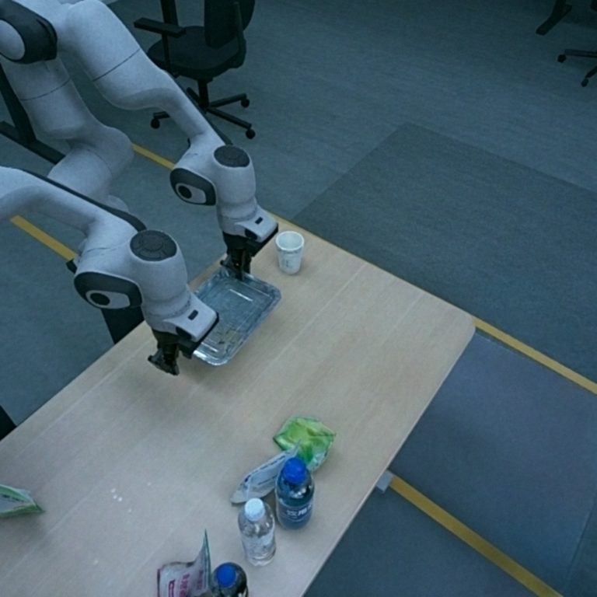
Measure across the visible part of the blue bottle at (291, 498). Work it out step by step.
True size ≈ 6.6 cm
Endpoints: (276, 498), (313, 498)
Size in pixels = 313 - 276 = 37 px
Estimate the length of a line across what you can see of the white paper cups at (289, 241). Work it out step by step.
True size ≈ 7.5 cm
Endpoints: (276, 241), (303, 241)
Size in pixels = 303 - 276 = 27 px
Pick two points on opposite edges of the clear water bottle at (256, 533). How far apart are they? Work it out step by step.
True size ≈ 5.7 cm
Endpoints: (240, 535), (274, 532)
Size in pixels = √((274 - 240)² + (535 - 532)²) = 34 px
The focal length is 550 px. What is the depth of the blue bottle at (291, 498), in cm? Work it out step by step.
Depth = focal length × true size / size in pixels = 550 × 6.6 / 37 = 98.1 cm
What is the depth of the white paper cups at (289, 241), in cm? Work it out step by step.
Depth = focal length × true size / size in pixels = 550 × 7.5 / 27 = 152.8 cm
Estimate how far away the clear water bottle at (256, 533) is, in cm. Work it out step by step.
Depth = focal length × true size / size in pixels = 550 × 5.7 / 34 = 92.2 cm
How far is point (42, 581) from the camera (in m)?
0.992
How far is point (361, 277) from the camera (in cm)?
150.9
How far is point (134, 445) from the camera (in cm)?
117.1
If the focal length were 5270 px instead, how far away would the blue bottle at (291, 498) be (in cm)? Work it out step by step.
Depth = focal length × true size / size in pixels = 5270 × 6.6 / 37 = 940.1 cm
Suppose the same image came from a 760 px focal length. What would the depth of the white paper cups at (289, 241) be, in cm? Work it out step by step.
Depth = focal length × true size / size in pixels = 760 × 7.5 / 27 = 211.1 cm
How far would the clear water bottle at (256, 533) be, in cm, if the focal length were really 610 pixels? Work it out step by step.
Depth = focal length × true size / size in pixels = 610 × 5.7 / 34 = 102.3 cm
